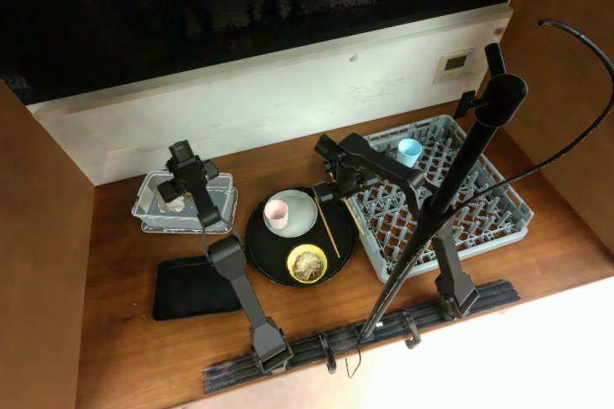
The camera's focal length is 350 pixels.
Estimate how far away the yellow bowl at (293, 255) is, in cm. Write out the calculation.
True span ≈ 11.8 cm
Edge pixels: (293, 276), (321, 249)
Apparent span = √((321 − 293)² + (276 − 249)²) = 39 px
Depth = focal length × true span / apparent span = 350 × 11.8 / 39 = 105.9 cm
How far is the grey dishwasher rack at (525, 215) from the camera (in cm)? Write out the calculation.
True span ≈ 23.3 cm
Edge pixels: (455, 232), (528, 207)
Apparent span = √((528 − 455)² + (232 − 207)²) = 77 px
Depth = focal length × true span / apparent span = 350 × 23.3 / 77 = 105.9 cm
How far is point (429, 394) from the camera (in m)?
1.50
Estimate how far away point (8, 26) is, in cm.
91.1
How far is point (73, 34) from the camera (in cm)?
96.5
